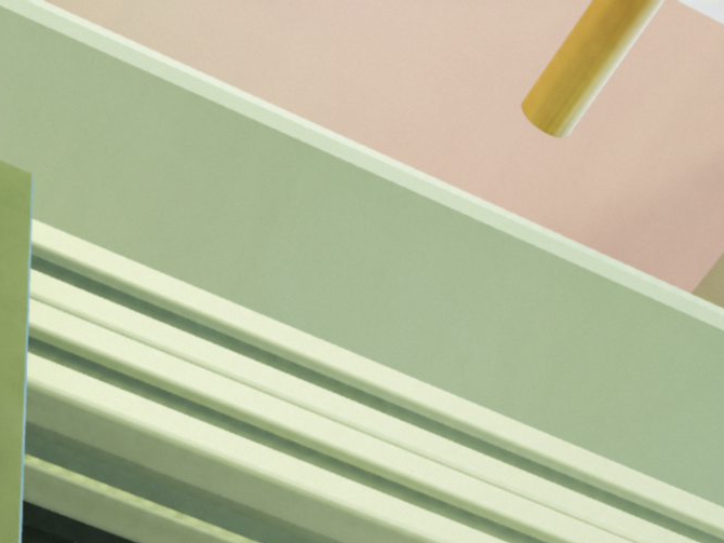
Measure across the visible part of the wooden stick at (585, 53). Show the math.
Physical size ≈ 1.5 cm
Opposite edges: (565, 38), (612, 72)
Apparent size = √((612 - 565)² + (72 - 38)²) = 58 px
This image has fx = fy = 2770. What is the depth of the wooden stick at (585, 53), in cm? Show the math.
Depth = focal length × physical size / apparent size = 2770 × 1.5 / 58 = 71.6 cm
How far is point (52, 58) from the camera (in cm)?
59.7
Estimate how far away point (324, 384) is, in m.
0.427
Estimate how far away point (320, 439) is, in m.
0.407
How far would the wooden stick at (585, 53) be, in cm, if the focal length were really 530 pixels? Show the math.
Depth = focal length × physical size / apparent size = 530 × 1.5 / 58 = 13.7 cm
